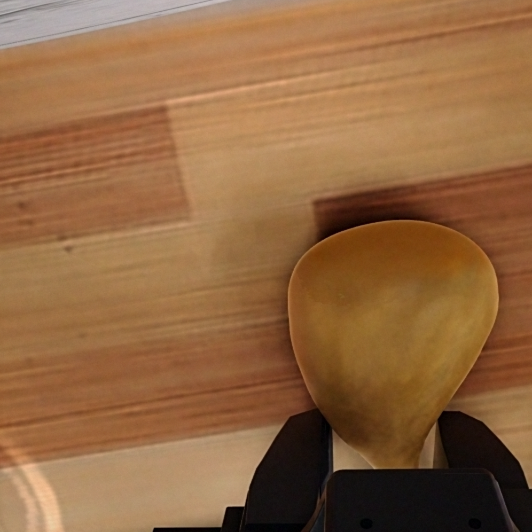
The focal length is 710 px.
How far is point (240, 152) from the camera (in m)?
0.177
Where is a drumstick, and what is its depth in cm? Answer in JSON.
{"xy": [416, 308], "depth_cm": 14.7}
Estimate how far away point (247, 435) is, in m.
0.194
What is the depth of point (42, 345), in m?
0.189
